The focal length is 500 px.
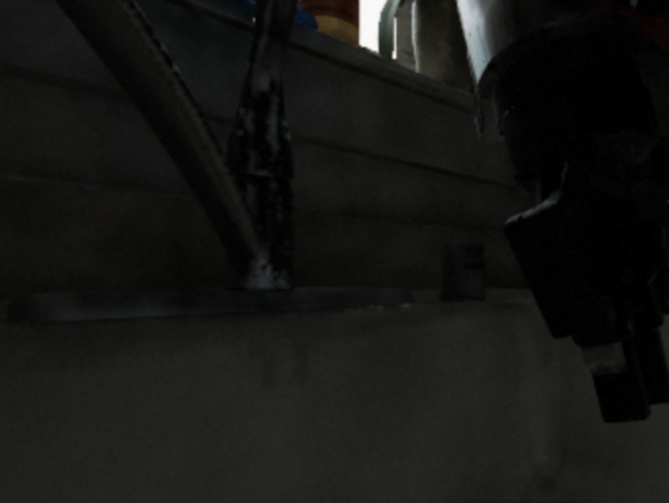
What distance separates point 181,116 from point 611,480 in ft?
1.354

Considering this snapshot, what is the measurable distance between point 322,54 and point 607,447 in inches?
17.90

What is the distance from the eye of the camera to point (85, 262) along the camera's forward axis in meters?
0.416

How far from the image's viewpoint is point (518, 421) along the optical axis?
0.425m

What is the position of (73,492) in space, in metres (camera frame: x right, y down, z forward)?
(-0.112, 0.113, 0.253)

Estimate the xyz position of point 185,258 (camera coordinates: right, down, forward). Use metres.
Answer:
(-0.109, 0.011, 0.452)

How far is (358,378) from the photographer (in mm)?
341

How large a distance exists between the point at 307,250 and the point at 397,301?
0.145 metres

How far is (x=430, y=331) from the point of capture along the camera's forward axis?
0.384 metres

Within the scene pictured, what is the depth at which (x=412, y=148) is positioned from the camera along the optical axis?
0.592m

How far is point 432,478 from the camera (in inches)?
14.22

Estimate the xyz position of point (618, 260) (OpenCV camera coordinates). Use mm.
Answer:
(129, 4, 199)

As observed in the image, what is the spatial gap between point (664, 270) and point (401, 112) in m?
0.390

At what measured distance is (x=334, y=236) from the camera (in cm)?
52.8

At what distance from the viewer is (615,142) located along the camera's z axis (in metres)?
0.207

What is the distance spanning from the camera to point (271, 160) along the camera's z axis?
34.2 centimetres
